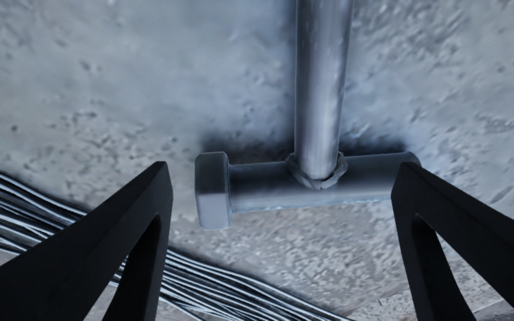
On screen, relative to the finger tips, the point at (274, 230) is lower.
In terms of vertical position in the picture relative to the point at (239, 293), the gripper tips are further up.
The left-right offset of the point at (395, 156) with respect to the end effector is 7.8 centimetres to the right.
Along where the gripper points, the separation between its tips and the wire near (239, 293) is 9.9 centimetres.
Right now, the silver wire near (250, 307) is 27.0 centimetres from the gripper tips.
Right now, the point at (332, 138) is 9.7 centimetres from the gripper tips.
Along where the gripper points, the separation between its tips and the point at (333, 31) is 7.9 centimetres.
